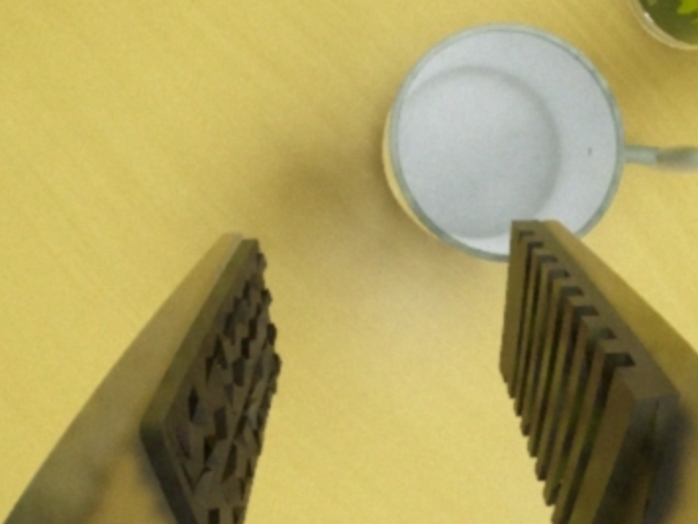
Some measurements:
Report the depth value at the light grey mug at x=516, y=156. Give it in cm. No need to be exact.
=> 24 centimetres
From where this photo was taken, how far away is point x=20, y=8, in cm? No need to be exact.
=> 26 centimetres
ok so point x=648, y=277 and point x=253, y=299, which one is further away from the camera in this shot
=> point x=648, y=277
Estimate the camera's range to point x=681, y=181. Give it in cm. No need to be exact.
=> 24 centimetres
